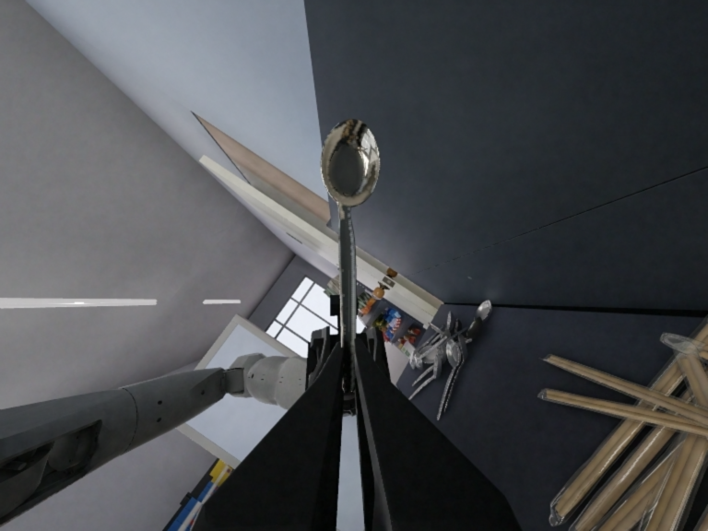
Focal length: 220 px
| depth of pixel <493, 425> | 32.7 cm |
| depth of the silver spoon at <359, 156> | 16.1 cm |
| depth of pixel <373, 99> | 22.0 cm |
